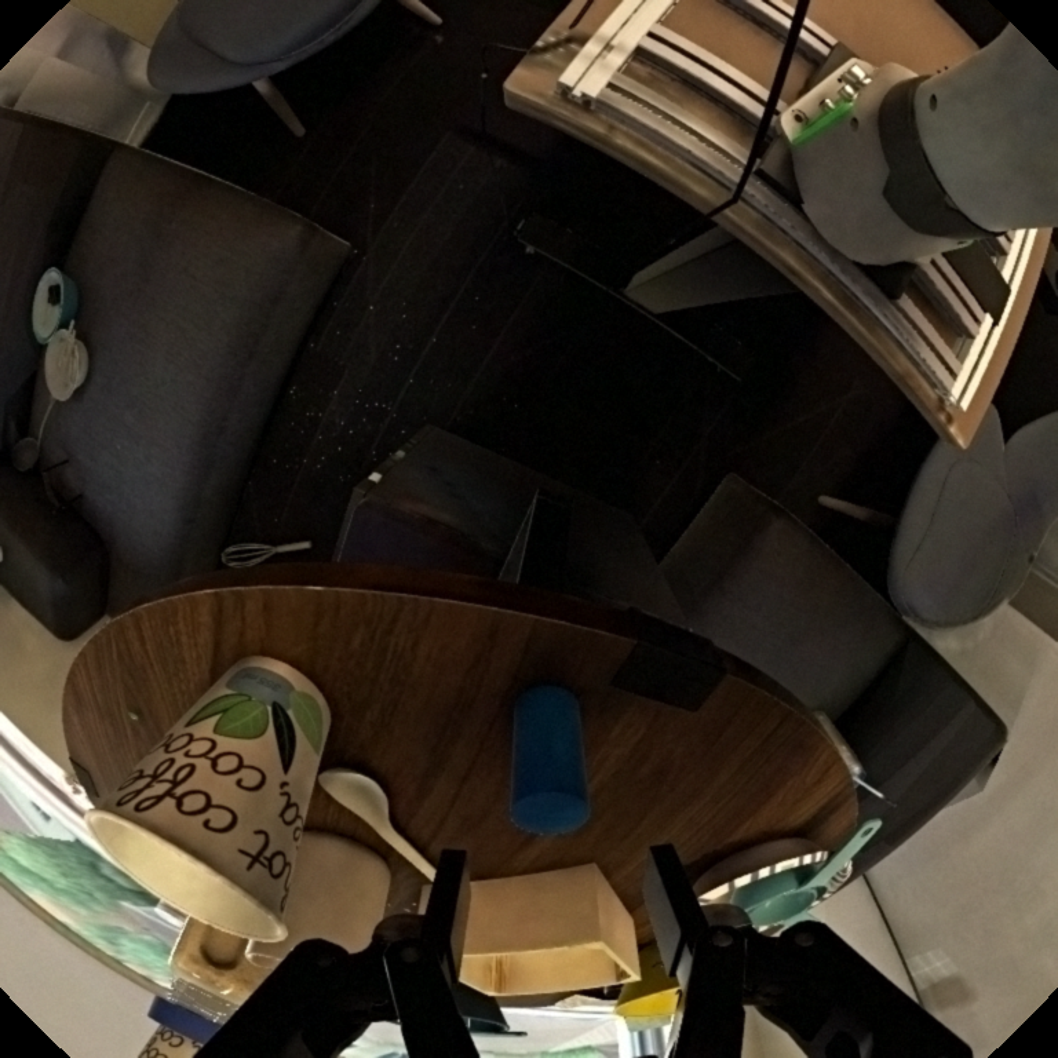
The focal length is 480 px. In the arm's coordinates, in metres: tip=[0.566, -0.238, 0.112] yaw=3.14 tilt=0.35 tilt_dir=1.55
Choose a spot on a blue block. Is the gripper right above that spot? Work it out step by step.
Blue block: pixel (555, 768)
Where the gripper would land: (549, 680)
Error right in the picture ≈ 0.001 m
Error up in the picture ≈ -0.003 m
Picture right, in the arm's axes = (cos(yaw), sin(yaw)) = (cos(3.14), sin(3.14)) = (-1.000, 0.002)
Picture up, in the arm's axes = (-sin(yaw), cos(yaw)) = (-0.002, -1.000)
Move = error right · picture right + error up · picture up = 0.001 · (-1.000, 0.002) + (-0.003) · (-0.002, -1.000) = (-0.001, 0.003) m
Goal = tip + move = (0.566, -0.238) + (-0.001, 0.003) = (0.565, -0.235) m
Length of the move = √((-0.001)² + 0.003²) = 0.003 m
Lined up (within 0.02 m)? 0.003 < 0.02, so yes
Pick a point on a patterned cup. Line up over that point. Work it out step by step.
Patterned cup: pixel (251, 779)
Where the gripper would land: (549, 680)
Error right in the picture ≈ -0.110 m
Error up in the picture ≈ 0.001 m
Picture right, in the arm's axes = (cos(yaw), sin(yaw)) = (cos(3.14), sin(3.14)) = (-1.000, 0.002)
Picture up, in the arm's axes = (-sin(yaw), cos(yaw)) = (-0.002, -1.000)
Move = error right · picture right + error up · picture up = -0.110 · (-1.000, 0.002) + 0.001 · (-0.002, -1.000) = (0.110, -0.001) m
Goal = tip + move = (0.566, -0.238) + (0.110, -0.001) = (0.676, -0.239) m
Length of the move = √(0.110² + (-0.001)²) = 0.110 m
Already lined up (within 0.02 m)? 0.110 ≥ 0.02, so no
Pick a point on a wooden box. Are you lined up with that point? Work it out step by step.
Wooden box: pixel (550, 955)
Where the gripper would land: (549, 680)
Error right in the picture ≈ 0.010 m
Error up in the picture ≈ -0.315 m
Picture right, in the arm's axes = (cos(yaw), sin(yaw)) = (cos(3.14), sin(3.14)) = (-1.000, 0.002)
Picture up, in the arm's axes = (-sin(yaw), cos(yaw)) = (-0.002, -1.000)
Move = error right · picture right + error up · picture up = 0.010 · (-1.000, 0.002) + (-0.315) · (-0.002, -1.000) = (-0.009, 0.315) m
Goal = tip + move = (0.566, -0.238) + (-0.009, 0.315) = (0.557, 0.077) m
Length of the move = √((-0.009)² + 0.315²) = 0.315 m
Lined up (within 0.02 m)? 0.315 ≥ 0.02, so no
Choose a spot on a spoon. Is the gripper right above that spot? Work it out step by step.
Spoon: pixel (336, 783)
Where the gripper would land: (549, 680)
Error right in the picture ≈ -0.117 m
Error up in the picture ≈ -0.080 m
Picture right, in the arm's axes = (cos(yaw), sin(yaw)) = (cos(3.14), sin(3.14)) = (-1.000, 0.002)
Picture up, in the arm's axes = (-sin(yaw), cos(yaw)) = (-0.002, -1.000)
Move = error right · picture right + error up · picture up = -0.117 · (-1.000, 0.002) + (-0.080) · (-0.002, -1.000) = (0.117, 0.080) m
Goal = tip + move = (0.566, -0.238) + (0.117, 0.080) = (0.683, -0.158) m
Length of the move = √(0.117² + 0.080²) = 0.142 m
Lined up (within 0.02 m)? 0.142 ≥ 0.02, so no
